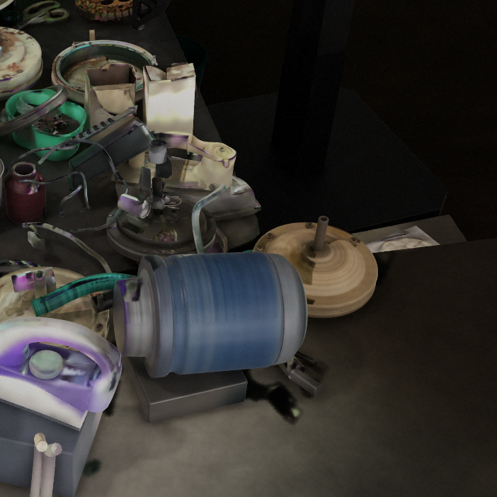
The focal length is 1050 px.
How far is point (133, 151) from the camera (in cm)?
167.1
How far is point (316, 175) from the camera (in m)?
2.686
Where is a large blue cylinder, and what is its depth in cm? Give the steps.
Location: (190, 340)
Edge pixels: (116, 344), (307, 313)
Apparent span = sqrt((307 - 116)**2 + (344 - 313)**2) = 193 px
True span ~ 24.5 cm
Depth = focal length * true span / apparent span = 1050 * 24.5 / 193 = 133.3 cm
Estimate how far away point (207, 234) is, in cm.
159.0
